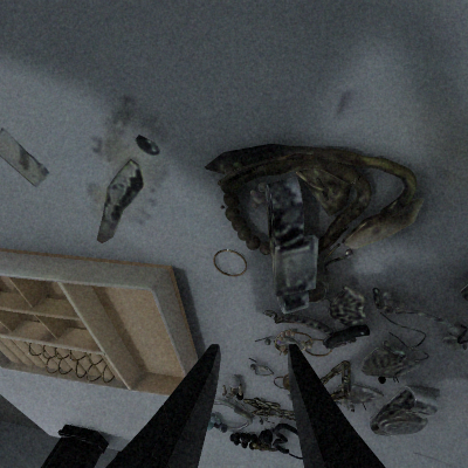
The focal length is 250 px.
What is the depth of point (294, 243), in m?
0.13
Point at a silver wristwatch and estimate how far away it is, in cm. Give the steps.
Pixel: (291, 250)
Edges: (269, 247), (317, 242)
Apparent span = √((317 - 269)² + (247 - 242)²) = 48 px
True span ≈ 2.5 cm
Depth = focal length · true span / apparent span = 250 · 2.5 / 48 = 13.0 cm
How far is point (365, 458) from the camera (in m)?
0.07
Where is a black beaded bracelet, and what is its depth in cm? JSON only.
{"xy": [255, 442], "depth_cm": 31.8}
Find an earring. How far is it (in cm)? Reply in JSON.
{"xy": [379, 369], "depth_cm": 20.1}
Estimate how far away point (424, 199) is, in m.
0.12
